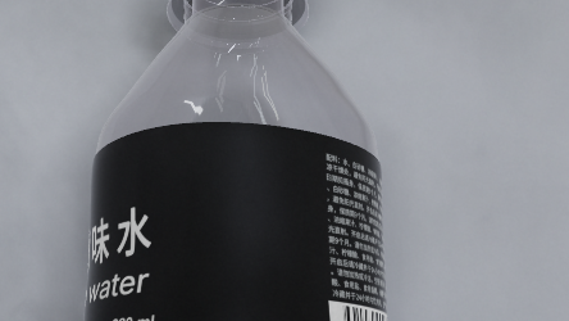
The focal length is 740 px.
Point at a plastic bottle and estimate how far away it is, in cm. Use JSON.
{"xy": [233, 294], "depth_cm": 12.7}
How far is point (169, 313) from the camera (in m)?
0.127
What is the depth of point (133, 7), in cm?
21.1
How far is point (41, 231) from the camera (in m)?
0.195
